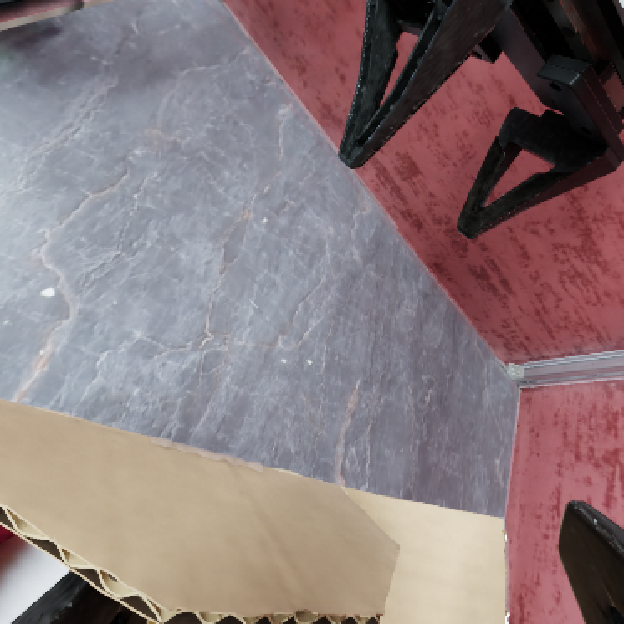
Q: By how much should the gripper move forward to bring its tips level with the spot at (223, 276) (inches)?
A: 9.8
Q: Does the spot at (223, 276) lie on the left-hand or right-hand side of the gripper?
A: left
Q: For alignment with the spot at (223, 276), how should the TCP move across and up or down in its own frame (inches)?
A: 4.0 to the left / 1.2 down
